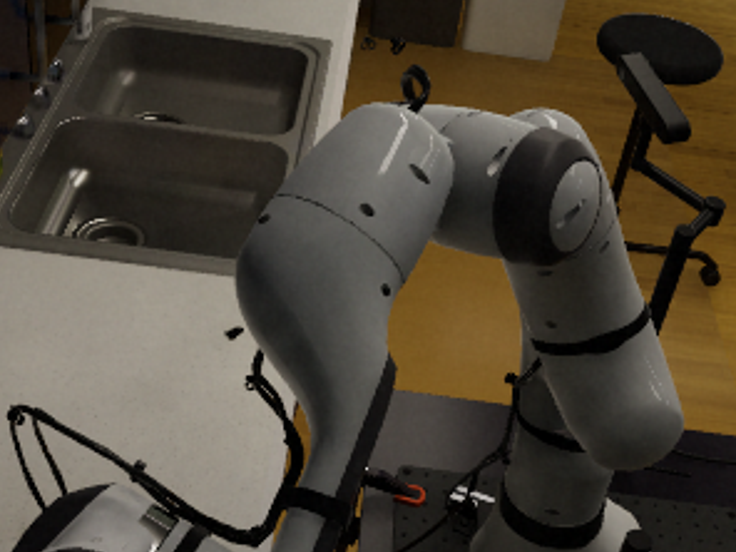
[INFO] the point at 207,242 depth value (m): 2.0
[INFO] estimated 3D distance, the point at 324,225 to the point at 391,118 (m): 0.1
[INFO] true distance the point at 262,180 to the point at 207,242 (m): 0.2
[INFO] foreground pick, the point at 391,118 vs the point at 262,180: point at 391,118
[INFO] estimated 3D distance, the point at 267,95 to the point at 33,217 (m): 0.7
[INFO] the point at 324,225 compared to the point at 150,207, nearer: point at 324,225
